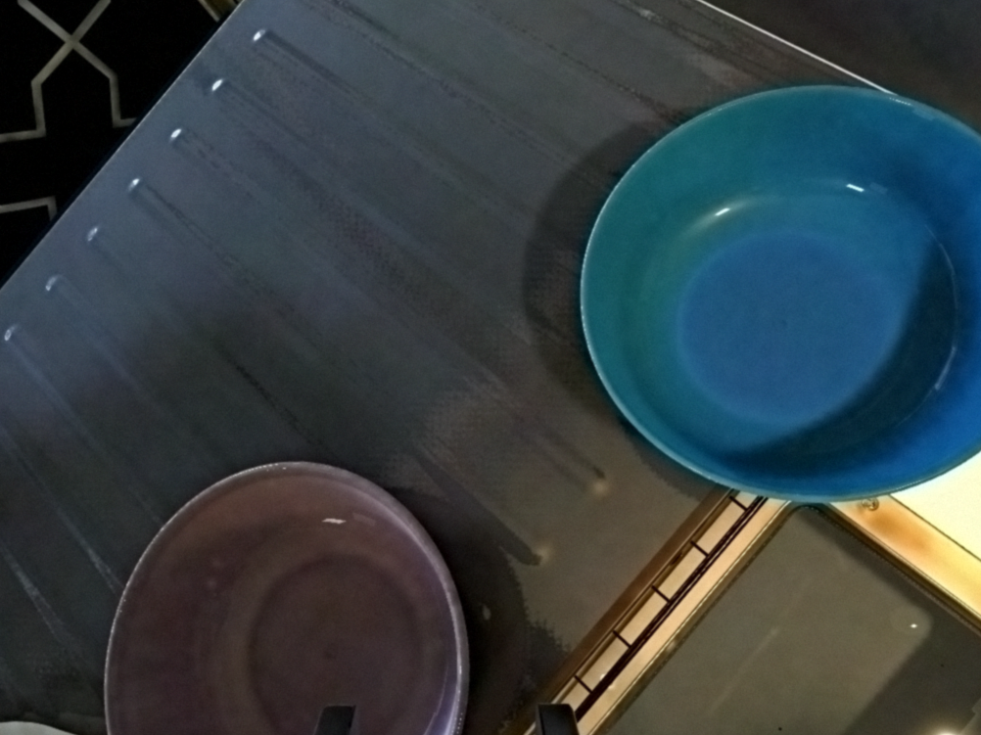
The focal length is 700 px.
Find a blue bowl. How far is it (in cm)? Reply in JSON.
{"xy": [813, 279], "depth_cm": 22.0}
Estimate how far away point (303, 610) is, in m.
0.240
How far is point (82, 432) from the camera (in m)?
0.290
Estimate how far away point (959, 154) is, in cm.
18.7
